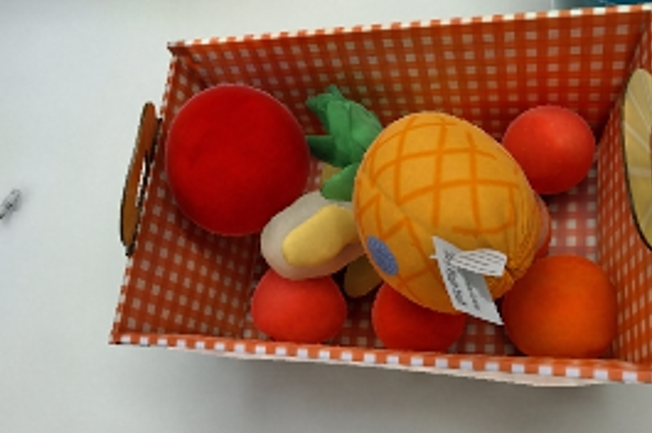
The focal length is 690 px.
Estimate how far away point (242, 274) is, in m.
0.43
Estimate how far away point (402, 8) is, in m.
0.49
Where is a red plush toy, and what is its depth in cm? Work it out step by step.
Position in the image: (227, 153)
Edge pixels: (182, 211), (285, 108)
Size in pixels = √((285 − 182)² + (211 − 108)²) = 146 px
Real size ≈ 7.7 cm
Depth = focal length × real size ÷ size in pixels = 690 × 7.7 ÷ 146 = 36.4 cm
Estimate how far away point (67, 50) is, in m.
0.58
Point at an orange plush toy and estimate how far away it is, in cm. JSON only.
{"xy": [481, 222], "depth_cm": 28.7}
